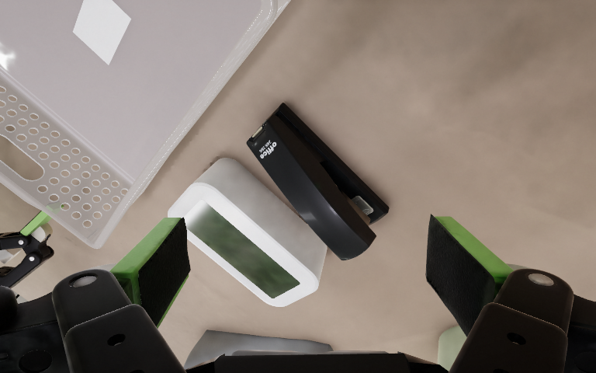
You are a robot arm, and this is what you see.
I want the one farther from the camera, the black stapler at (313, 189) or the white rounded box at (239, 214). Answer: white rounded box
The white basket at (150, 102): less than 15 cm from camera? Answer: no
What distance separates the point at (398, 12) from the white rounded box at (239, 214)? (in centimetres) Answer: 17.6
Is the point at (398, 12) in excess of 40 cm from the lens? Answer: no
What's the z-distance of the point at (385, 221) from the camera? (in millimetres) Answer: 285
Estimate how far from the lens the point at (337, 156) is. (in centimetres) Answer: 26.1
